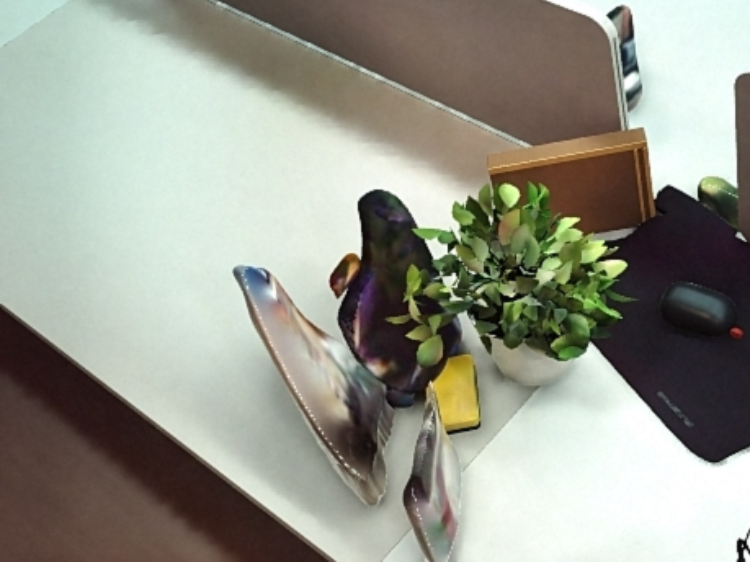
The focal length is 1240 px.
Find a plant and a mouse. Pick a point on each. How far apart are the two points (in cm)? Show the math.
Plant: pixel (518, 278), depth ~ 147.7 cm
Mouse: pixel (705, 311), depth ~ 166.9 cm
Gap across the image ~ 25.5 cm
Depth gap = 166.9 - 147.7 = 19.2 cm
Straight-line distance = sqrt(gap across the image**2 + depth gap**2) = sqrt(25.5**2 + 19.2**2) = 31.9 cm
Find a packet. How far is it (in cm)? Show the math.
Pixel: (337, 402)
Edge pixels: (264, 268), (387, 472)
Span in pixels = sqrt((387 - 264)**2 + (472 - 268)**2) = 238 px
Physical span ~ 32.3 cm
Depth = focal length * physical span / span in pixels = 1240 * 32.3 / 238 = 168.3 cm
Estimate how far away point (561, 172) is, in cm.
175.5
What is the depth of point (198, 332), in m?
1.845
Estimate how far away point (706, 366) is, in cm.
165.5
